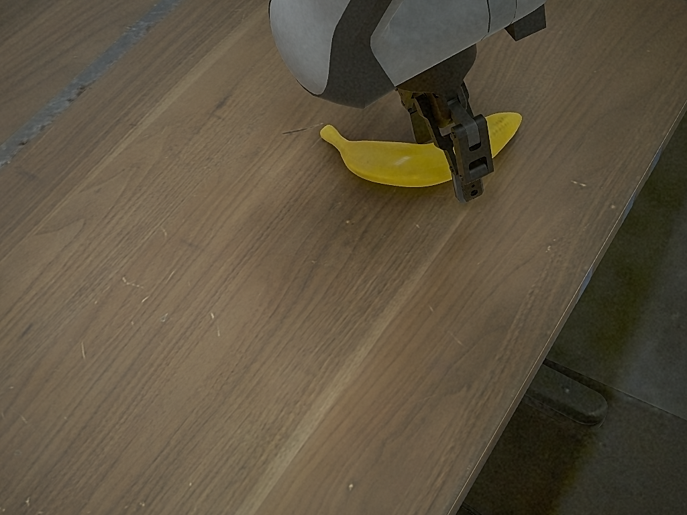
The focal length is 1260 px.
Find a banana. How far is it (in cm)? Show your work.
Pixel: (428, 160)
Edge pixels: (381, 183), (388, 141)
Size in the image = √((388 − 381)² + (183 − 141)²) = 43 px
Physical size ≈ 3.5 cm
Depth = focal length × physical size ÷ size in the image = 1260 × 3.5 ÷ 43 = 102.6 cm
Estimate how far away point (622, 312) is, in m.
1.891
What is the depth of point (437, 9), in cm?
72.7
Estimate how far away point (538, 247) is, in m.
0.996
